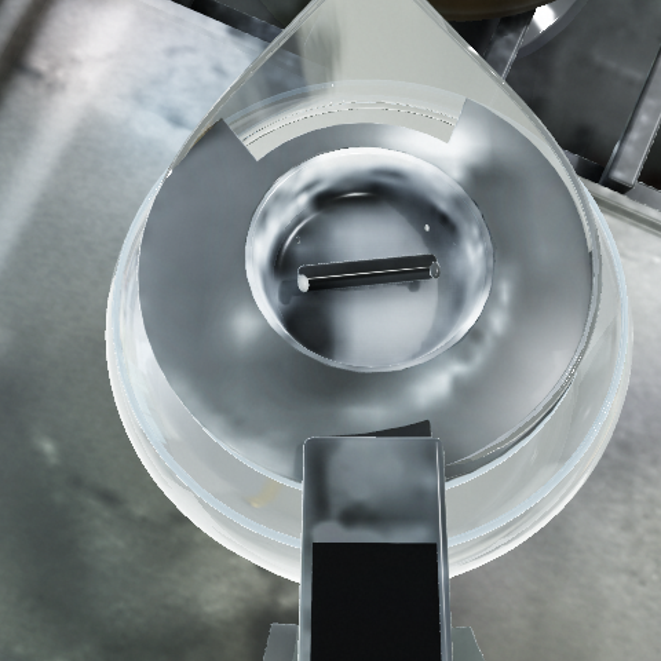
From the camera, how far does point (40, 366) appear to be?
0.252 meters

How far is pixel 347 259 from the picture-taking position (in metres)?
0.161

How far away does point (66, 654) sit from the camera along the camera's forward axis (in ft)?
0.785

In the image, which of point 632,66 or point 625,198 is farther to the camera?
point 632,66

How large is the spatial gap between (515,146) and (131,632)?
0.191 meters

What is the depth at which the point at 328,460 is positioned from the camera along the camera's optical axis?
0.130 metres

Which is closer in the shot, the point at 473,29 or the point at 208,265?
the point at 208,265

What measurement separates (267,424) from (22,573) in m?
0.153

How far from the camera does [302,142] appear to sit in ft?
0.517

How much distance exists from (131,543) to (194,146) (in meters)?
0.143

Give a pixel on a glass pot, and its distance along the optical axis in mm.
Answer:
(362, 174), 162 mm

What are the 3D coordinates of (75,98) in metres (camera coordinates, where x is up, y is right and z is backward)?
(0.083, -0.091, -0.266)

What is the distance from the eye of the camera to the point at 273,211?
15.5cm

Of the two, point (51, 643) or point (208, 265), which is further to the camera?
point (51, 643)

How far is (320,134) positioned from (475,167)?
0.034 meters

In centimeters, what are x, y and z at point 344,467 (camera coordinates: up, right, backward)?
(-2.4, 0.3, -12.9)

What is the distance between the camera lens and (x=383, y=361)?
152 mm

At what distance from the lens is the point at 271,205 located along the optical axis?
15.4 cm
